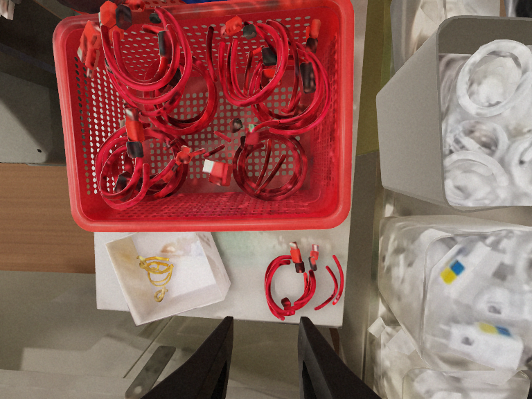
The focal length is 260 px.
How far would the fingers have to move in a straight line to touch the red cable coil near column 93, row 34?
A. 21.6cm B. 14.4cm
A
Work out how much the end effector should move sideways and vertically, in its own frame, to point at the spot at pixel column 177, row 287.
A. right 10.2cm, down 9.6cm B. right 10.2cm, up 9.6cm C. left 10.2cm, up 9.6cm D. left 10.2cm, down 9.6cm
D
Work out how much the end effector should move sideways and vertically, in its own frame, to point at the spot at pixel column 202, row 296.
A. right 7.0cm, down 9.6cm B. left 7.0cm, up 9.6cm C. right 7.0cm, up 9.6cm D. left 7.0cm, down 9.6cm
D
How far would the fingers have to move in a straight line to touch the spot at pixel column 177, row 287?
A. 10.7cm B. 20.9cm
B
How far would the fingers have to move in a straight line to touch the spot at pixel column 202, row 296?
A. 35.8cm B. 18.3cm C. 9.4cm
B
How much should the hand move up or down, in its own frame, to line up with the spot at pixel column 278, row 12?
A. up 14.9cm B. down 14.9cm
A
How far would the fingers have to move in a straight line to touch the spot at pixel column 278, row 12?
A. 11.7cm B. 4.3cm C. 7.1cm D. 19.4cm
D
